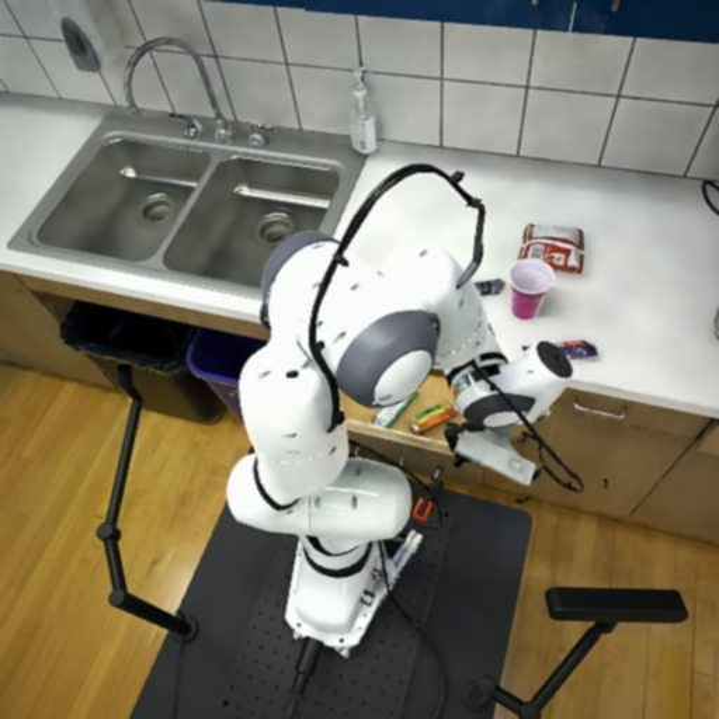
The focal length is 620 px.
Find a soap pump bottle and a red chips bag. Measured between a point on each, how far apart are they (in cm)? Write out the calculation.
Soap pump bottle: at (358, 117), depth ≈ 158.8 cm
Red chips bag: at (562, 250), depth ≈ 138.2 cm
Difference in the image plane ≈ 58.7 cm
Depth difference = 158.8 − 138.2 = 20.6 cm
Total distance = √(difference in the image plane² + depth difference²) = √(58.7² + 20.6²) = 62.2 cm
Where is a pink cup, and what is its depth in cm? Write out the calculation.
Location: (535, 274)
Opposite edges: (531, 258), (531, 318)
Apparent size = 318 − 258 = 60 px
Physical size ≈ 13.0 cm
Distance from the camera = focal length × physical size / apparent size = 620 × 13.0 / 60 = 134.3 cm
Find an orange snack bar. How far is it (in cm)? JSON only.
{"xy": [440, 417], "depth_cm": 139.8}
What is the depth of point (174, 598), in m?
1.96
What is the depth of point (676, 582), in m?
1.84
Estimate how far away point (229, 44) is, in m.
1.60
